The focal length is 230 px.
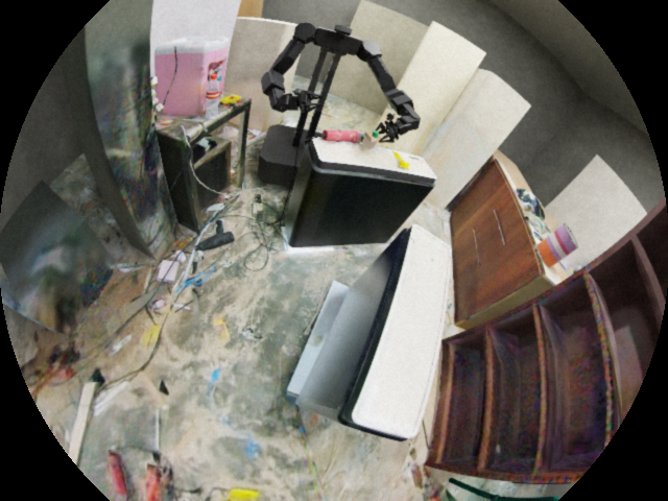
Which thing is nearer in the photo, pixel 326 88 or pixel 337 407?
pixel 337 407

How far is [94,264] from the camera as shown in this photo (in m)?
0.82

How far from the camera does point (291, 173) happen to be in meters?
1.62

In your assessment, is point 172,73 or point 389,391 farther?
point 172,73

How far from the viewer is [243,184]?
163.7 cm

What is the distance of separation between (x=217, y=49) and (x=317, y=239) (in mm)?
1237

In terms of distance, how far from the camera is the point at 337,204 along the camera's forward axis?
1222 mm

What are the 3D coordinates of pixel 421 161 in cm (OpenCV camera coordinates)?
(55.4, -56.7, 132.5)

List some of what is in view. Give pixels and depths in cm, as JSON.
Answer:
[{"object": "long grey strip", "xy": [328, 312], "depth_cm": 130.9}, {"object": "white topped black counter", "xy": [375, 347], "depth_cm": 59.9}, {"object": "grey flat panel", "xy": [76, 244], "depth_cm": 64.8}, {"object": "striped tin", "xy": [564, 237], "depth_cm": 83.8}]

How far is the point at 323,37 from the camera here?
910mm

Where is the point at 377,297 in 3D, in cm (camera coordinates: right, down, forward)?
(15.1, 16.6, 78.7)

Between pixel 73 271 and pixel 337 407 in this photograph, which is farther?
pixel 73 271

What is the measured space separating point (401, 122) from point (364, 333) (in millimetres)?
963

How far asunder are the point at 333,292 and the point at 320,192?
0.61 m

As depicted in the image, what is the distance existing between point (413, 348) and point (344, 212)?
2.862 ft

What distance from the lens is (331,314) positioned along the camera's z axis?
51.51 inches

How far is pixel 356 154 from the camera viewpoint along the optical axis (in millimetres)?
1090

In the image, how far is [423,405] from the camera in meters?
0.52
